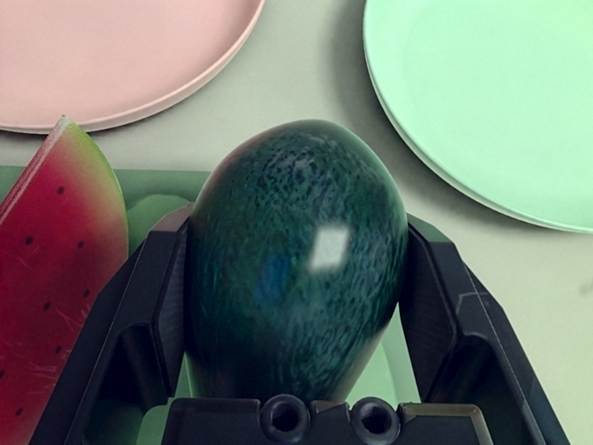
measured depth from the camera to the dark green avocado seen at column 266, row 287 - 8.4 centimeters
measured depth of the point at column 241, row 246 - 8.6 centimeters
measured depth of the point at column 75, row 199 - 13.3 centimeters
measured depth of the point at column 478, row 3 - 24.0 centimeters
